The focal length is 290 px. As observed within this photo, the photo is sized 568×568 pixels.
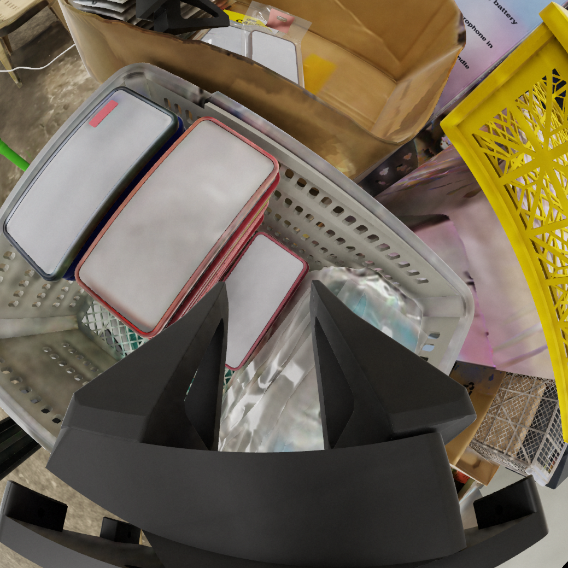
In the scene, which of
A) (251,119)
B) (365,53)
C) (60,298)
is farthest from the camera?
(365,53)

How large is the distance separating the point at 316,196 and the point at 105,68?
31.7 centimetres

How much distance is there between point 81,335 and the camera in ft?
1.188

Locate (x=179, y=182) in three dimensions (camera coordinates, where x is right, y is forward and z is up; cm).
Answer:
(-7.4, 18.9, 7.2)

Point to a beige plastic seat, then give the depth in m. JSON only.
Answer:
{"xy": [8, 66], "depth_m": 0.655}

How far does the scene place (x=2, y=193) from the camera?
2.621 ft

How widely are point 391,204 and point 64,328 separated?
1.805ft

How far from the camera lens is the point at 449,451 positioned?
0.710 m

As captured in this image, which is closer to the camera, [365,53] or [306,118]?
[306,118]

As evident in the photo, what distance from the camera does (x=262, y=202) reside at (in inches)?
8.40

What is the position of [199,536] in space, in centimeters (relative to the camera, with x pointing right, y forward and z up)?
(-1.1, 3.1, -3.8)

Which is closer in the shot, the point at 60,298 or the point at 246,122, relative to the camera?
the point at 246,122

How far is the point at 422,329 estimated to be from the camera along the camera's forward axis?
0.961ft

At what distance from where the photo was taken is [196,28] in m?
0.173

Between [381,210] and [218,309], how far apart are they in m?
0.179

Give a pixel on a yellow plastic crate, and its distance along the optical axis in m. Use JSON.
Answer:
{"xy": [517, 79], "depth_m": 0.098}

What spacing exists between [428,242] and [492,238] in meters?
0.082

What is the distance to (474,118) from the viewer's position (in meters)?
0.141

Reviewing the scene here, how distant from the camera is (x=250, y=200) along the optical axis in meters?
0.200
